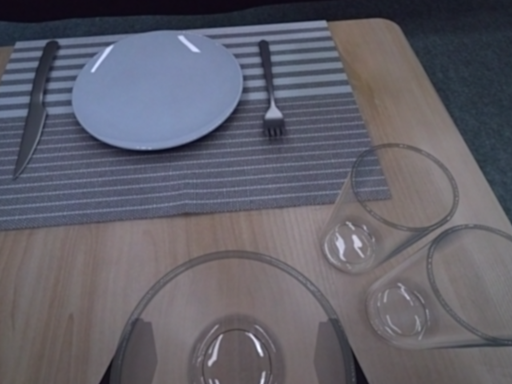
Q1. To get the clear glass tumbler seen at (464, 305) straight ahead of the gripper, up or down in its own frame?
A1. down

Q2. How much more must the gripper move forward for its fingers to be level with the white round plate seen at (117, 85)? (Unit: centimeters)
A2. about 31.8 centimeters

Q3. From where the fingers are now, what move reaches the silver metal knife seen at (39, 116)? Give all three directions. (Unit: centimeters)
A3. left: 23.8 centimeters, up: 5.0 centimeters, forward: 28.6 centimeters

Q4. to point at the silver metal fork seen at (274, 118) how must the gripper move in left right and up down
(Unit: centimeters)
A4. right: 4.2 centimeters, up: 4.9 centimeters

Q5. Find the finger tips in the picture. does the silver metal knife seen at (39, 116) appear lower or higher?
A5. higher

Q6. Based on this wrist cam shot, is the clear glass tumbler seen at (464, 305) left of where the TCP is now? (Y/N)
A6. N

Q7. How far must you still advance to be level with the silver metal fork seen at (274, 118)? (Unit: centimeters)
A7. about 27.7 centimeters

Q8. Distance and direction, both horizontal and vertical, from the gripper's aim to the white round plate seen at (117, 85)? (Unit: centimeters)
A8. left: 15.1 centimeters, up: 8.3 centimeters

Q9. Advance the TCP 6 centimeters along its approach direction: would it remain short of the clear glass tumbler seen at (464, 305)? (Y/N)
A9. Y

